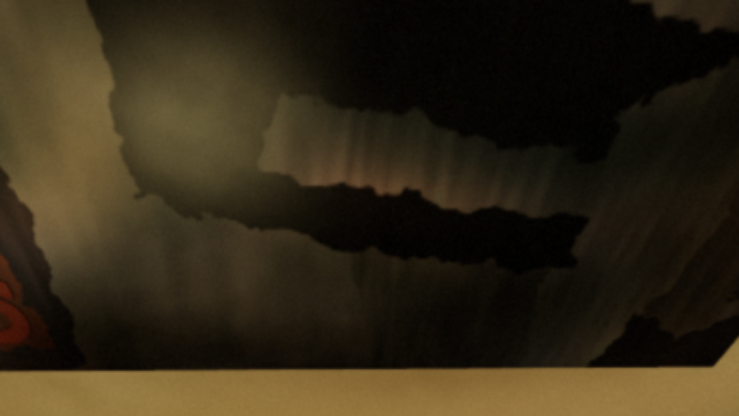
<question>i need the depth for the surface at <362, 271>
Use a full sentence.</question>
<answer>The surface at <362, 271> appears at a camera distance of 70 mm.</answer>
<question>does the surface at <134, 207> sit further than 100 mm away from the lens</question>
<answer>no</answer>
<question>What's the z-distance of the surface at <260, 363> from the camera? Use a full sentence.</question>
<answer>Measured from the camera, the surface at <260, 363> is 81 mm away.</answer>
